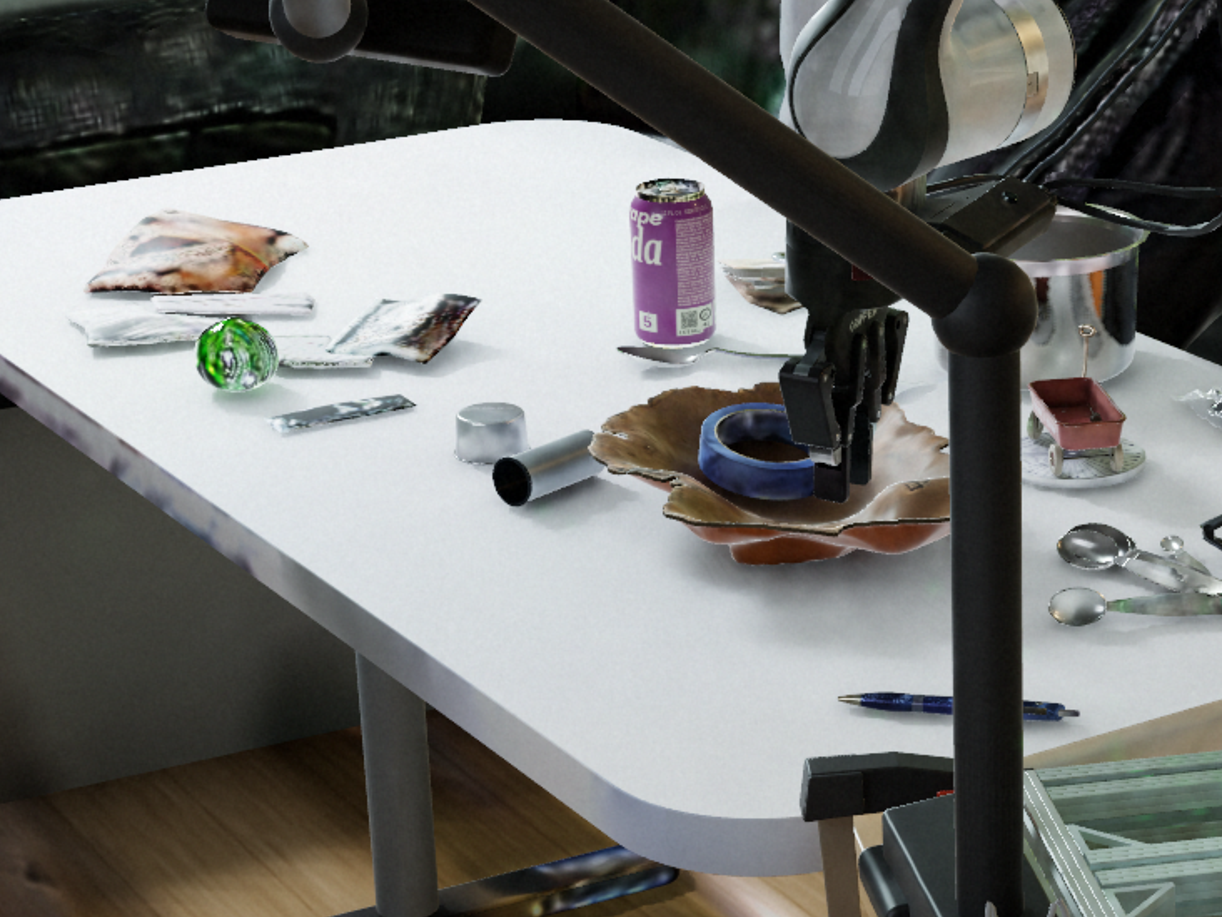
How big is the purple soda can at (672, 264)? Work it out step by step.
True span: about 13.1 cm
Edges: (670, 179), (675, 347)
Span in the image = sqrt((675 - 670)^2 + (347 - 179)^2) = 168 px
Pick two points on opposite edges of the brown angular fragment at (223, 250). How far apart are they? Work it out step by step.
True span: about 16.2 cm
Edges: (111, 250), (301, 250)
Span in the image = 301 - 111 = 190 px
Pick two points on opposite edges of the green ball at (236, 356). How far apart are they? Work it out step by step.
True span: about 6.2 cm
Edges: (198, 337), (273, 374)
Span in the image = sqrt((273 - 198)^2 + (374 - 337)^2) = 84 px
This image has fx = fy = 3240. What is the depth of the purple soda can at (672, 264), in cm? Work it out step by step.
Depth = focal length * true span / span in the image = 3240 * 13.1 / 168 = 252.6 cm
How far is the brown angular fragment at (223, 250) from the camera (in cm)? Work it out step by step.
Depth = focal length * true span / span in the image = 3240 * 16.2 / 190 = 276.3 cm
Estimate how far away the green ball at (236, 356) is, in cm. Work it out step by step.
Depth = focal length * true span / span in the image = 3240 * 6.2 / 84 = 239.1 cm
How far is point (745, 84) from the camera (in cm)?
371.0
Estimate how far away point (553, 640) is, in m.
2.00
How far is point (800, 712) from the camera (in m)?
1.90
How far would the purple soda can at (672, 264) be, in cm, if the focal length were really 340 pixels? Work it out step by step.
Depth = focal length * true span / span in the image = 340 * 13.1 / 168 = 26.5 cm
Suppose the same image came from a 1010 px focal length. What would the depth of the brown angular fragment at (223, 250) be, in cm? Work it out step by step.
Depth = focal length * true span / span in the image = 1010 * 16.2 / 190 = 86.1 cm
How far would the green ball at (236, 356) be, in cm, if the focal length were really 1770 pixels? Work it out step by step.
Depth = focal length * true span / span in the image = 1770 * 6.2 / 84 = 130.6 cm
